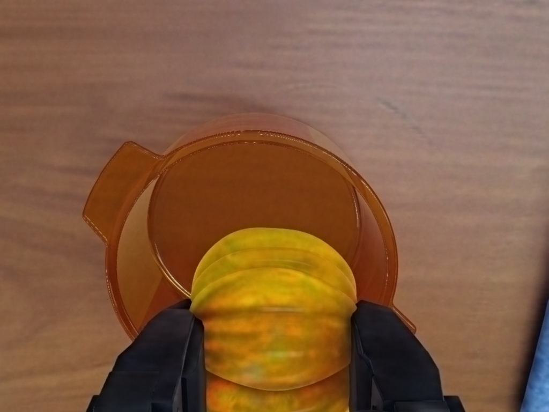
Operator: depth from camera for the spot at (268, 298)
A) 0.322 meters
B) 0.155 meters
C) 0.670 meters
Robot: B) 0.155 meters
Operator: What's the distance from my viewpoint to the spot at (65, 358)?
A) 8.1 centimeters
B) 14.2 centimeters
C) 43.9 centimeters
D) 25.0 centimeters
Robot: D) 25.0 centimeters
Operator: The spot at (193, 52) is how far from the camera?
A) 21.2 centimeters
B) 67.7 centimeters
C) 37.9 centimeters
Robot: A) 21.2 centimeters
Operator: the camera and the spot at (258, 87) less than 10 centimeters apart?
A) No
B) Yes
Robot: A) No
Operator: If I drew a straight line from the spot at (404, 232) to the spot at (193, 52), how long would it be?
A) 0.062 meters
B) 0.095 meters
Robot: B) 0.095 meters
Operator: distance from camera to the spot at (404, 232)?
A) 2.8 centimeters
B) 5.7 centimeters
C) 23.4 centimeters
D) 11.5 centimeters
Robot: C) 23.4 centimeters
